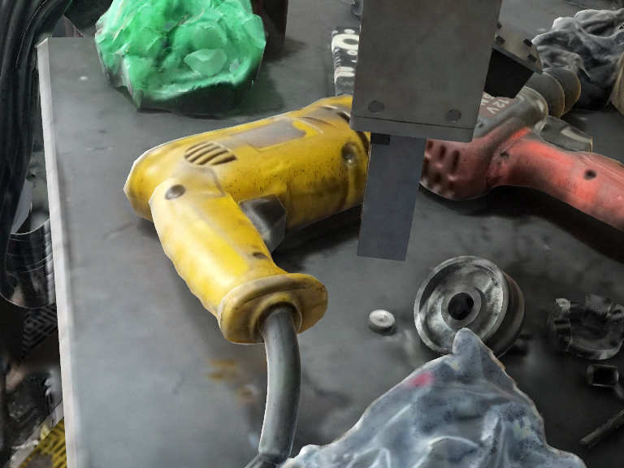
If I'm looking through this camera, how far away is the dark grey ring at x=562, y=309? A rough figure will do. Tell me briefly. -> Looks like 47 centimetres.
Depth-wise, the spot at pixel x=188, y=247 or the yellow corded drill at x=286, y=163: which comes first? Tell me briefly. -> The spot at pixel x=188, y=247, by the look of it.
Between the black bush at x=598, y=373 and the spot at pixel x=269, y=10, how much farther out is the latter? A rough figure will do. Answer in a sentence. -> I'd say 26 centimetres.
